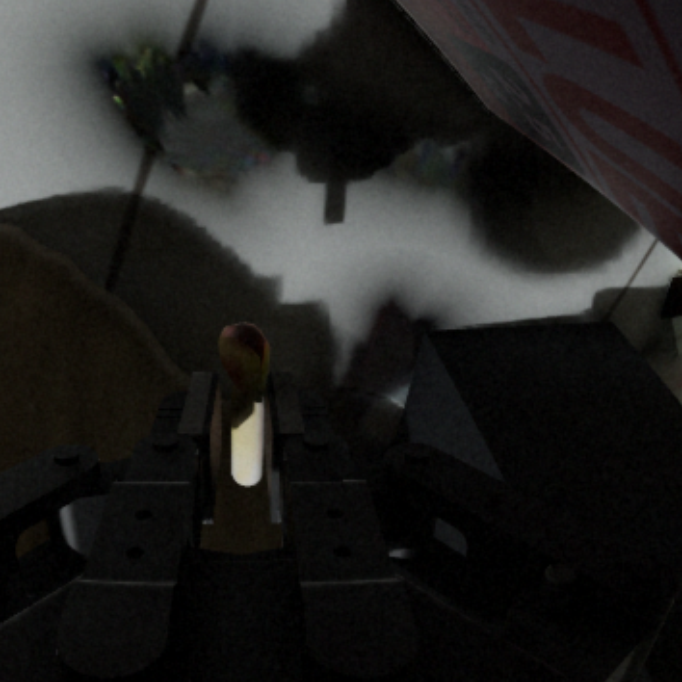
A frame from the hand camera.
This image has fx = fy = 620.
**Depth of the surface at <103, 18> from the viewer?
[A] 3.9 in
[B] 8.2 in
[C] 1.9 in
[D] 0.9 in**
[B] 8.2 in

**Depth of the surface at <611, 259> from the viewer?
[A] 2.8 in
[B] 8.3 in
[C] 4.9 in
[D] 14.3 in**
[D] 14.3 in

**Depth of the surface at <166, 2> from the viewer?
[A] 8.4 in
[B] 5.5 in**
[A] 8.4 in

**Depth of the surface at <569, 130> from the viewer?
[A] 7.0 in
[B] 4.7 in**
[A] 7.0 in

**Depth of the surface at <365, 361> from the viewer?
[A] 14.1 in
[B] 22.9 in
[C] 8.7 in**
[A] 14.1 in

